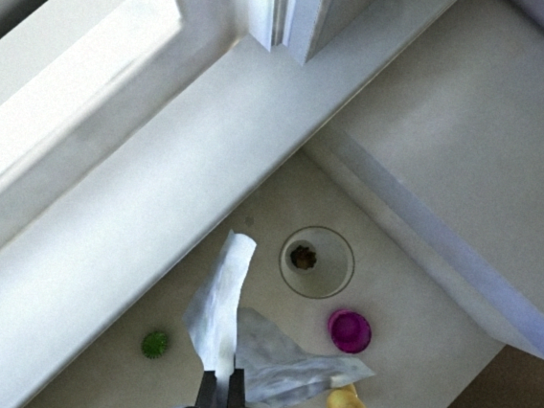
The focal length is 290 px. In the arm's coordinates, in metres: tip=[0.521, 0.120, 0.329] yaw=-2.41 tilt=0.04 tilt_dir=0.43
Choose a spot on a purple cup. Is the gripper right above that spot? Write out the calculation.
Purple cup: pixel (350, 339)
Going straight down, the gripper lands at: (246, 285)
Offset right in the picture: about 0.161 m
Offset up in the picture: about -0.079 m
Picture right, in the arm's axes = (cos(yaw), sin(yaw)) = (cos(-2.41), sin(-2.41)) = (-0.744, -0.668)
Picture up, in the arm's axes = (-sin(yaw), cos(yaw)) = (0.668, -0.744)
Move = offset right * picture right + offset up * picture up = 0.161 * (-0.744, -0.668) + (-0.079) * (0.668, -0.744) = (-0.173, -0.049) m
New position = tip + move = (0.521, 0.120) + (-0.173, -0.049) = (0.348, 0.071) m
Length of the move = sqrt((-0.173)^2 + (-0.049)^2) = 0.180 m
Lined up (within 0.02 m)? 0.180 >= 0.02, so no
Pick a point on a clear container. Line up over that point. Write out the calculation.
Clear container: pixel (312, 280)
Going straight down, the gripper lands at: (246, 285)
Offset right in the picture: about 0.100 m
Offset up in the picture: about 0.015 m
Picture right, in the arm's axes = (cos(yaw), sin(yaw)) = (cos(-2.41), sin(-2.41)) = (-0.744, -0.668)
Picture up, in the arm's axes = (-sin(yaw), cos(yaw)) = (0.668, -0.744)
Move = offset right * picture right + offset up * picture up = 0.100 * (-0.744, -0.668) + 0.015 * (0.668, -0.744) = (-0.064, -0.078) m
New position = tip + move = (0.521, 0.120) + (-0.064, -0.078) = (0.457, 0.042) m
Length of the move = sqrt((-0.064)^2 + (-0.078)^2) = 0.101 m
Already lined up (within 0.02 m)? 0.101 >= 0.02, so no
